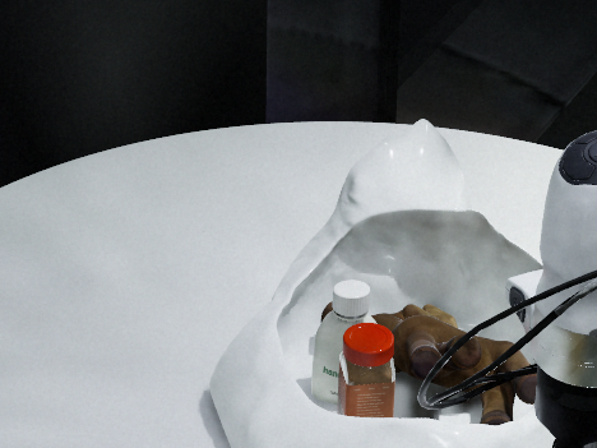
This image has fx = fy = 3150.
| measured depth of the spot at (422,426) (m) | 2.6 |
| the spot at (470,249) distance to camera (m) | 2.8 |
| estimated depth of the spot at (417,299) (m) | 2.8 |
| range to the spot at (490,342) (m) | 2.7 |
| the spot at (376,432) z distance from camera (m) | 2.6 |
